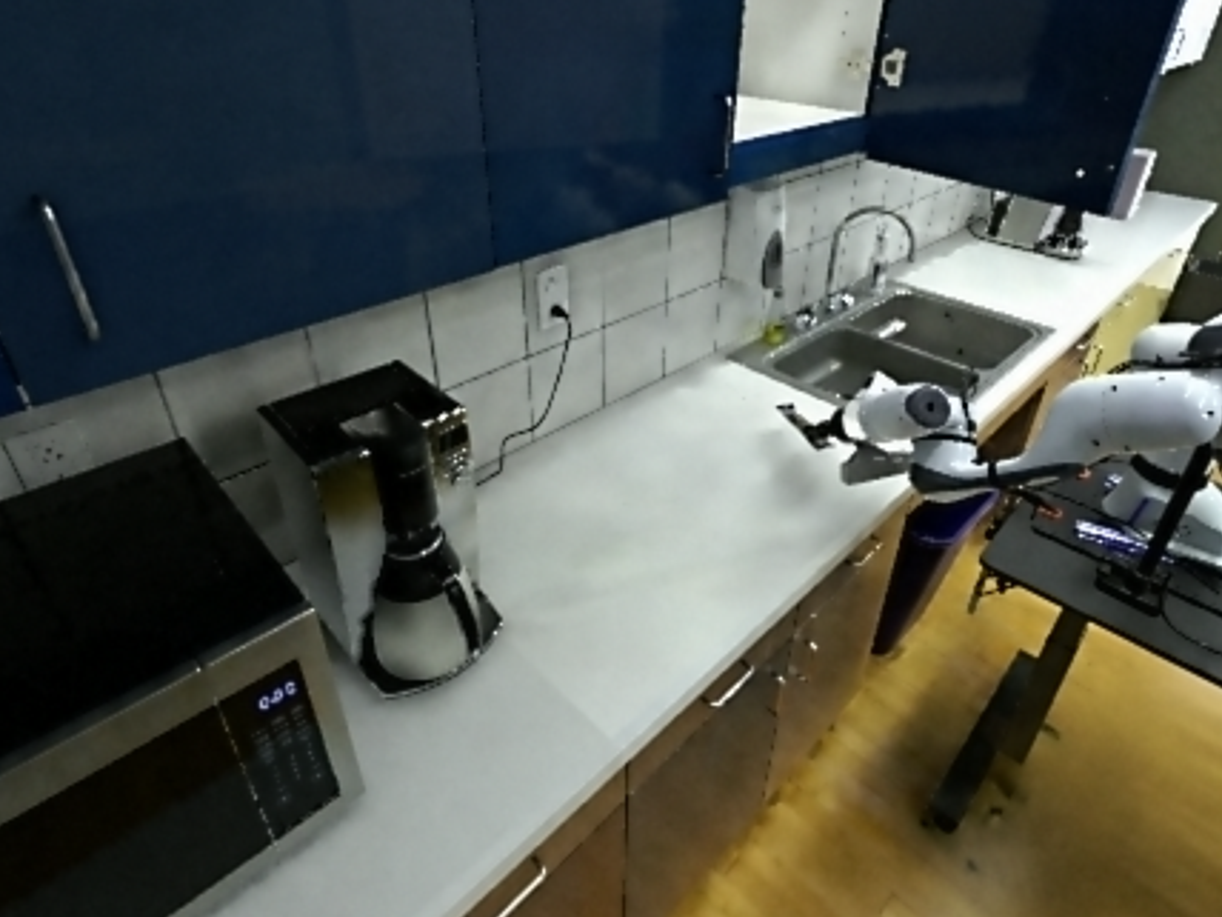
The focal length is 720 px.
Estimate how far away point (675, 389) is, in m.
1.72
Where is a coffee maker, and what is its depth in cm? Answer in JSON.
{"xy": [418, 464], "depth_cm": 88.8}
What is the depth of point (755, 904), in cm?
154.0
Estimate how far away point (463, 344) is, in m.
1.30
